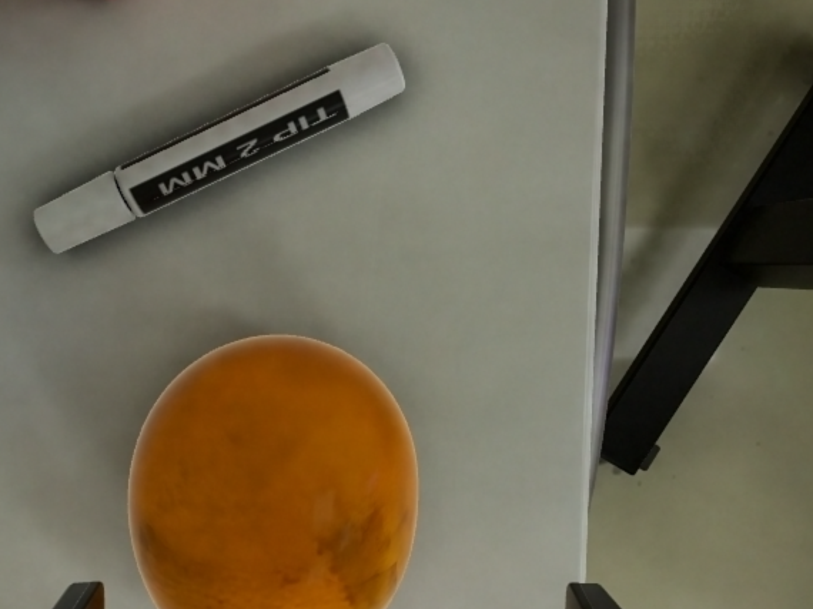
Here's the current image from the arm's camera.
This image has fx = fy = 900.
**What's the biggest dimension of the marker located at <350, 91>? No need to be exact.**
I make the marker located at <350, 91> about 0.09 meters.

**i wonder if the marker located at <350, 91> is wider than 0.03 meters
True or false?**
false

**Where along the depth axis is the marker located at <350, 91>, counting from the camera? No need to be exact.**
Estimated at 0.27 meters.

